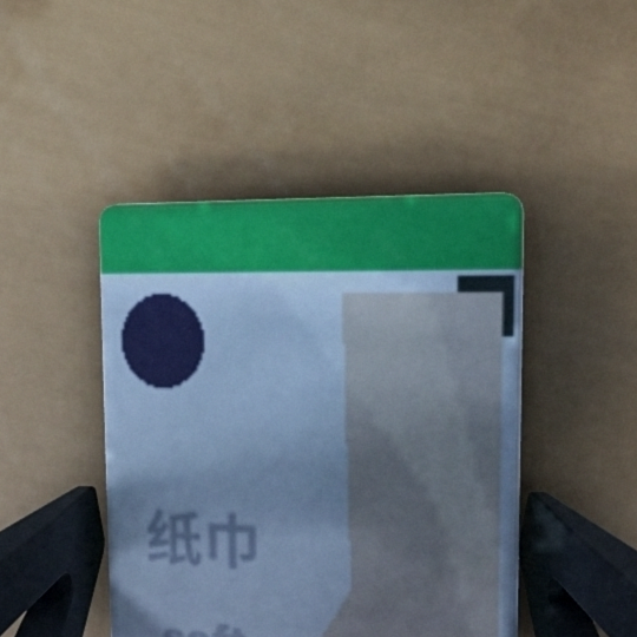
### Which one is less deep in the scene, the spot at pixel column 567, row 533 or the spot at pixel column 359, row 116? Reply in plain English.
Of the spot at pixel column 567, row 533 and the spot at pixel column 359, row 116, the lower depth value goes to the spot at pixel column 567, row 533.

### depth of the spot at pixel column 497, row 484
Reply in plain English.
The spot at pixel column 497, row 484 has a depth from the camera of 3.6 inches.

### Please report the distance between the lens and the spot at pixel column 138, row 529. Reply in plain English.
In camera coordinates, the spot at pixel column 138, row 529 has a depth of 4.0 inches.

